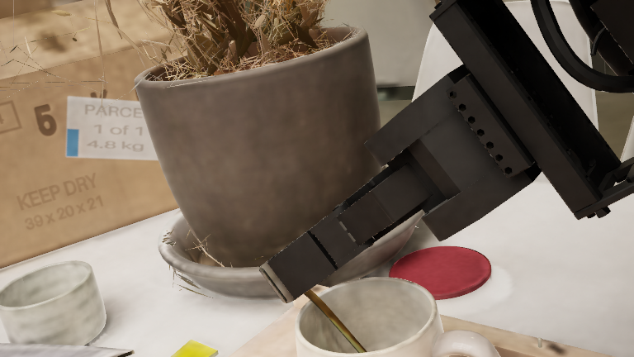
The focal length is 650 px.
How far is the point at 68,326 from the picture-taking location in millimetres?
548

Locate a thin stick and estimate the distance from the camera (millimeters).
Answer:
(333, 321), 393 millimeters

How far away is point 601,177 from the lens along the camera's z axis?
26.3cm

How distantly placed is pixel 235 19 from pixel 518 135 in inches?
14.72

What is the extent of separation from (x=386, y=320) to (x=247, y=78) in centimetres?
22.1

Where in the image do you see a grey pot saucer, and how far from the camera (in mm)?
(186, 252), 650 mm

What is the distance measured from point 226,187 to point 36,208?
1.111 feet

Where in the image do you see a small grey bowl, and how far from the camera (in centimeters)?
(53, 289), 61.4 centimeters

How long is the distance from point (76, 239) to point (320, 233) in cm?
56.8

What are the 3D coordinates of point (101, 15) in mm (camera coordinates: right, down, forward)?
(-270, -204, 810)

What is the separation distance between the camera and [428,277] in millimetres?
558

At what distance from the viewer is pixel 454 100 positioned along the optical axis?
0.824ft

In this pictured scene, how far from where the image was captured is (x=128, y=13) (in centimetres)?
81.8

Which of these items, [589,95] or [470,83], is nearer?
[470,83]

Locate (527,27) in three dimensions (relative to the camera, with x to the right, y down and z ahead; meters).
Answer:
(0.478, -0.341, 1.469)

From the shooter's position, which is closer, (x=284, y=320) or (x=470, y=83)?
(x=470, y=83)

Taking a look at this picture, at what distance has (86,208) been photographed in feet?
2.627

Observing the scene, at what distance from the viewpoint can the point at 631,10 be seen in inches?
8.41

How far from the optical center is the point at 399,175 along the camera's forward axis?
0.285 meters

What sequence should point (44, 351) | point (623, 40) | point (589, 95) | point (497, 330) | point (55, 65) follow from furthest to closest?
point (589, 95), point (55, 65), point (44, 351), point (497, 330), point (623, 40)
